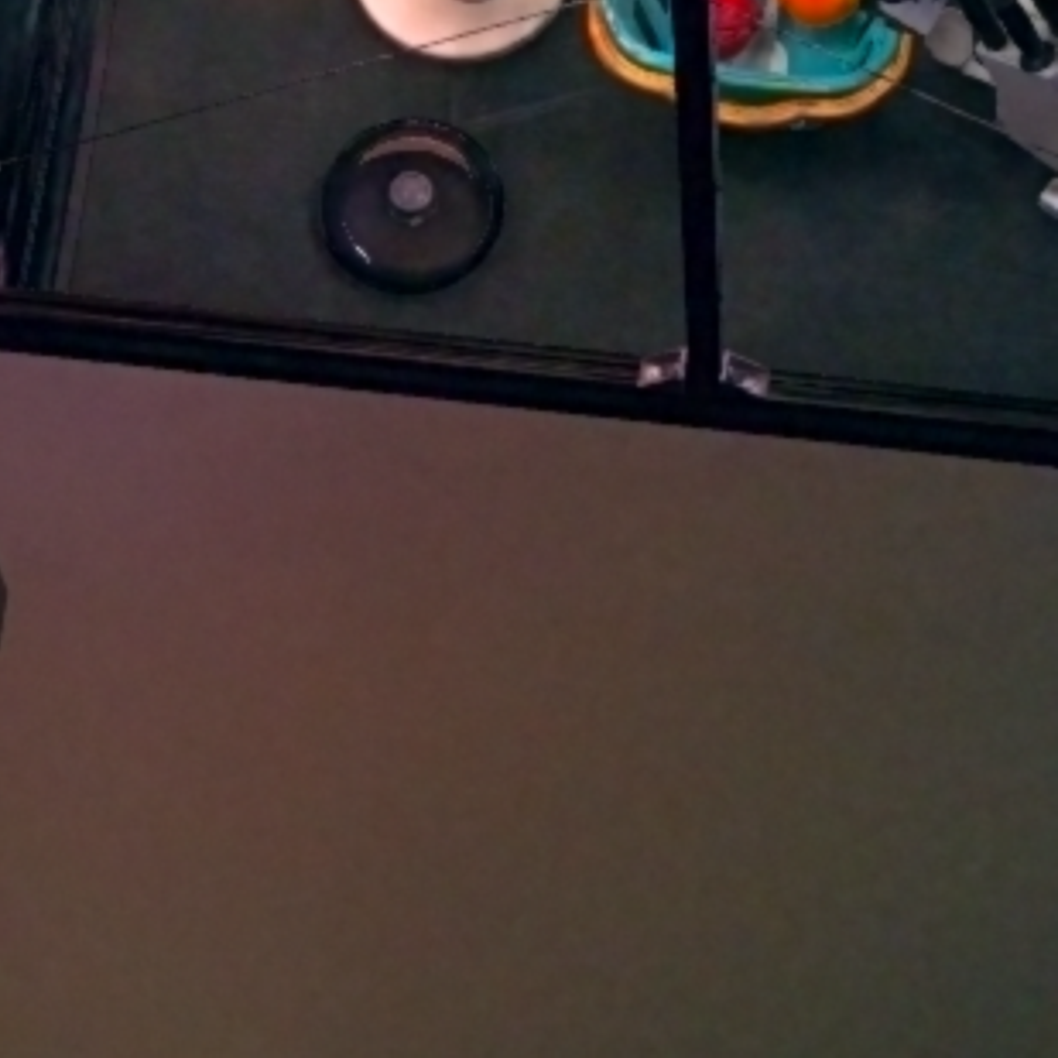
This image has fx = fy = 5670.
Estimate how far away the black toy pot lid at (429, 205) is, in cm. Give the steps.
True size ≈ 11.8 cm
Edge pixels: (315, 205), (506, 205)
Size in pixels = 506 - 315 = 191 px
Distance from the camera = focal length · true size / size in pixels = 5670 · 11.8 / 191 = 350.3 cm
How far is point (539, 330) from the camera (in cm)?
349.0
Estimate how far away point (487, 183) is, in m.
3.514
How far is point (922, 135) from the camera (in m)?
3.501
